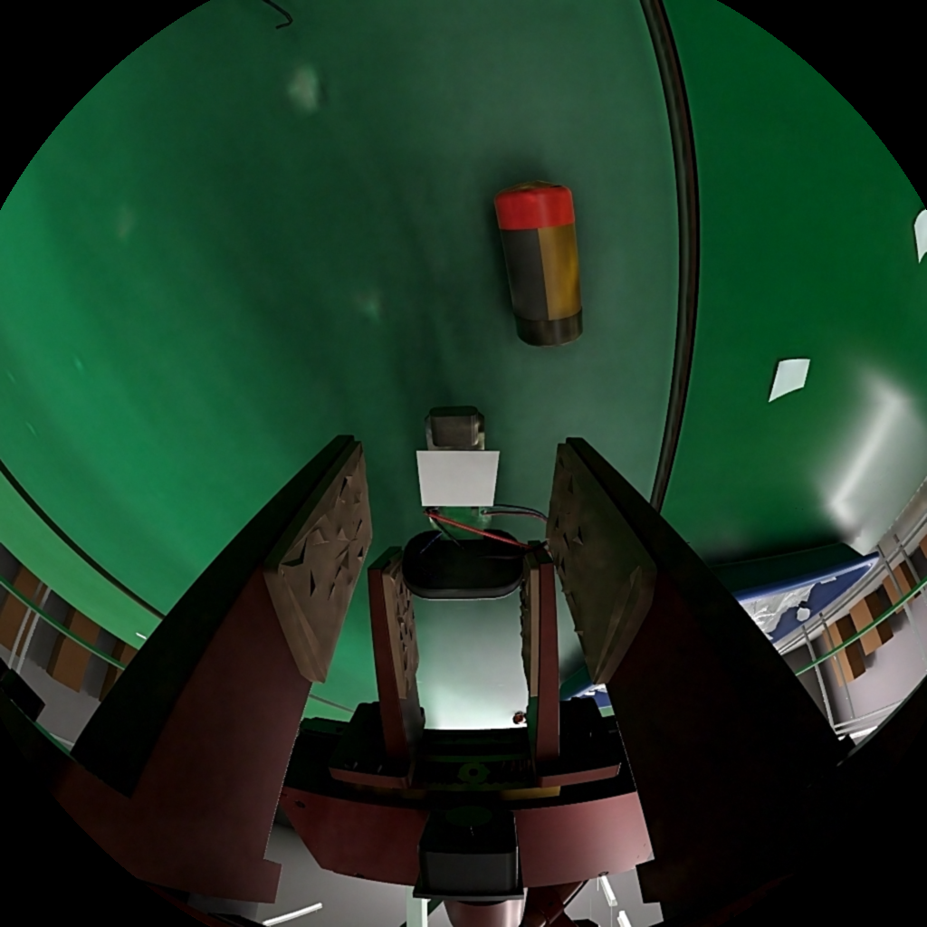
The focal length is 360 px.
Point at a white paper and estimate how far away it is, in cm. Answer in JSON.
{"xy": [446, 483], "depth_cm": 8.0}
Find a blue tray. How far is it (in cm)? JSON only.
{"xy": [740, 579], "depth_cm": 16.0}
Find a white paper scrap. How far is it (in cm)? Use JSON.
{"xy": [793, 377], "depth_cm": 9.0}
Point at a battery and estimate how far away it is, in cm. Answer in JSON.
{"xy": [544, 316], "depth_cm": 7.1}
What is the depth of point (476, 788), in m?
0.079
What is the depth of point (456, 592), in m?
0.089
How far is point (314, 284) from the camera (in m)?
0.078
